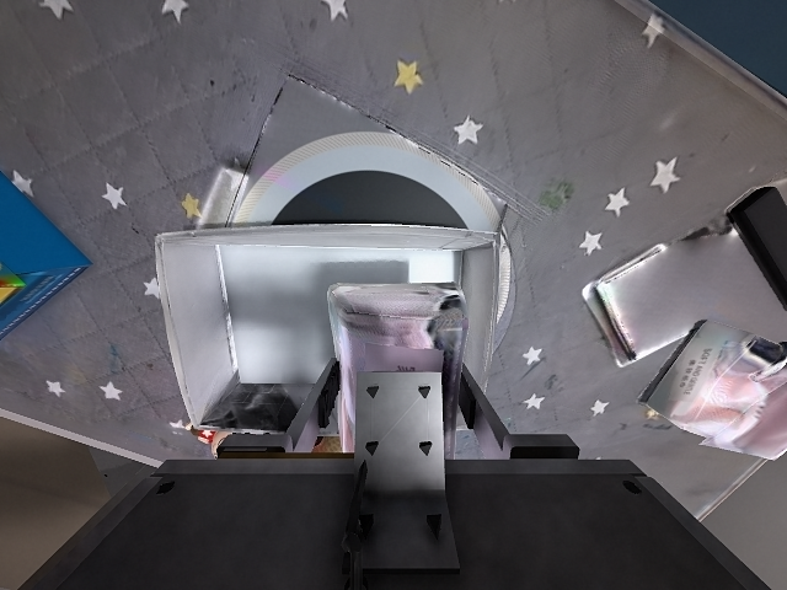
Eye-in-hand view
What's the left-right and up-down distance between where the gripper is pointing and the pink tissue pack located at (732, 407) in m? No need to be exact.
Right by 0.37 m, then down by 0.09 m.
How far forward must the end effector still travel before its fingertips come level with the pink tissue pack located at (732, 407) in m? No need to be exact.
Approx. 0.07 m.
